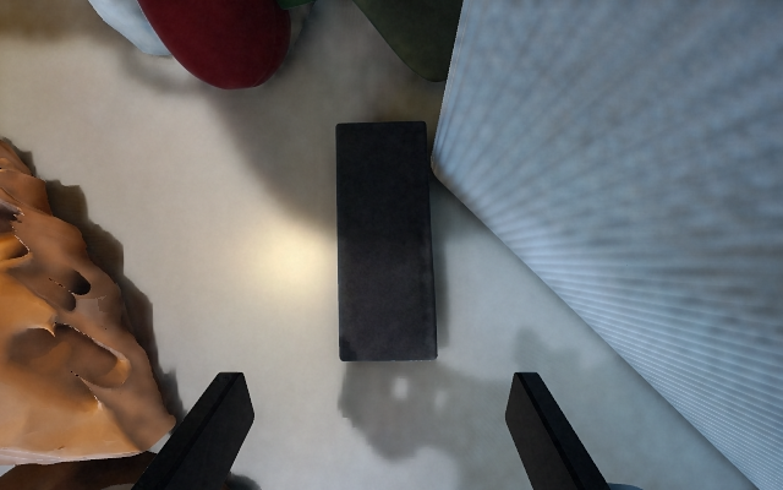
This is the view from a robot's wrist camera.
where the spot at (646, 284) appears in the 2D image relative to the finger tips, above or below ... above
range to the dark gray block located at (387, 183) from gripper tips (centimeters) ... 8.7
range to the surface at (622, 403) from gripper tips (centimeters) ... 16.1
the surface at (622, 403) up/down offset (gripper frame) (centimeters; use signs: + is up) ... -6.9
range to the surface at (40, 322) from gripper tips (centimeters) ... 16.1
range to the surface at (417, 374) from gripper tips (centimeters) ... 7.4
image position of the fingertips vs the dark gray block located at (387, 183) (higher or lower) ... lower
